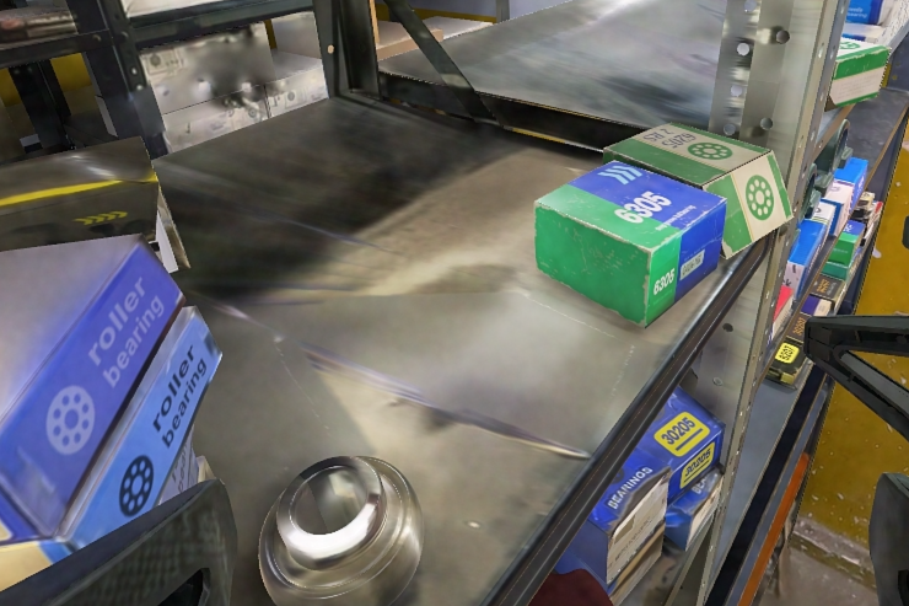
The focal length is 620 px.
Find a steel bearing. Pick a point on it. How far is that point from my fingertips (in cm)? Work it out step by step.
Where the fingertips would meet: pixel (537, 516), depth ≈ 9.2 cm
Steel bearing: pixel (353, 514), depth ≈ 19.8 cm
Ahead = object depth - fingertip depth = 19.8 - 9.2 = 10.6 cm
Right of the fingertips ≈ -5.3 cm
Down from the fingertips ≈ 5.1 cm
Distance = √(ahead² + right² + down²) = √(10.6² + (-5.3)² + 5.1²) = 12.9 cm
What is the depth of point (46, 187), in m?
0.313
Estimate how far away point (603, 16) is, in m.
0.790
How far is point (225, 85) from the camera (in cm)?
107.1
